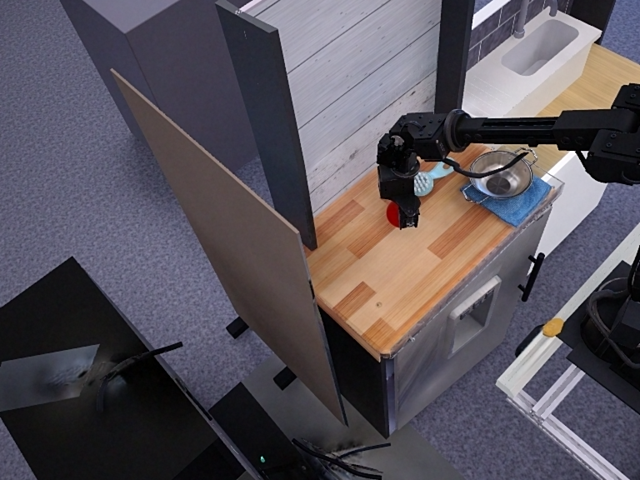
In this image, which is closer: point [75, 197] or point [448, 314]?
point [448, 314]

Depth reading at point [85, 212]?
71.4 in

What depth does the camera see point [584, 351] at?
31.1 in

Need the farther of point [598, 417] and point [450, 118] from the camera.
point [598, 417]

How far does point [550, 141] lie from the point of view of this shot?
23.4 in

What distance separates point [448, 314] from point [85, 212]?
49.6 in

